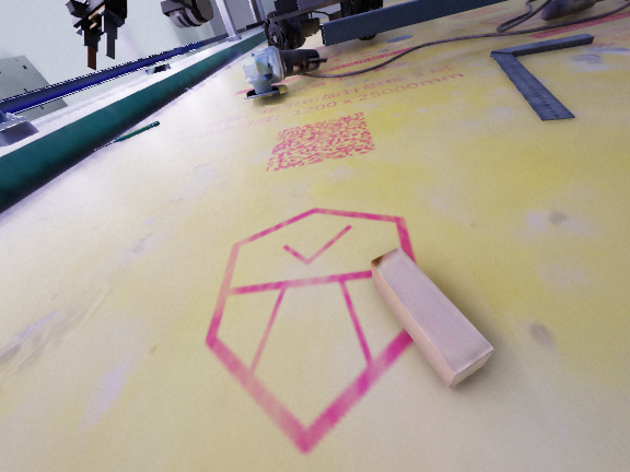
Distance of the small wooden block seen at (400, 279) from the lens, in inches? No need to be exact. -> 5
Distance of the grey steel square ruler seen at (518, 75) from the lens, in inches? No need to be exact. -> 13
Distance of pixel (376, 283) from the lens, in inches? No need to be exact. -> 6
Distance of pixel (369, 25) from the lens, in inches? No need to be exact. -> 16
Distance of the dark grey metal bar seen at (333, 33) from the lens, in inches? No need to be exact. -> 16
